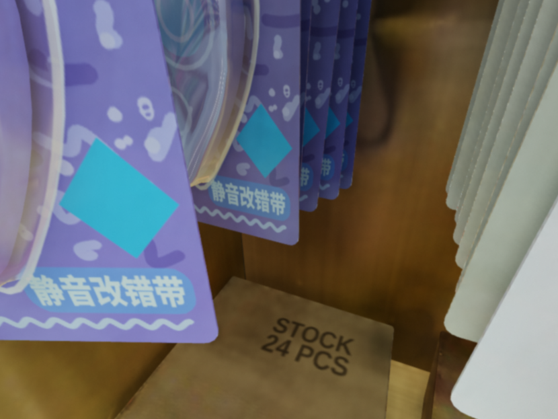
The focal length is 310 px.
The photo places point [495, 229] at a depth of 59 millimetres.
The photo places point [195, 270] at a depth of 70 millimetres.
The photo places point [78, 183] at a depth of 63 millimetres.
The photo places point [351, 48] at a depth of 138 millimetres.
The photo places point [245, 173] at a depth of 125 millimetres.
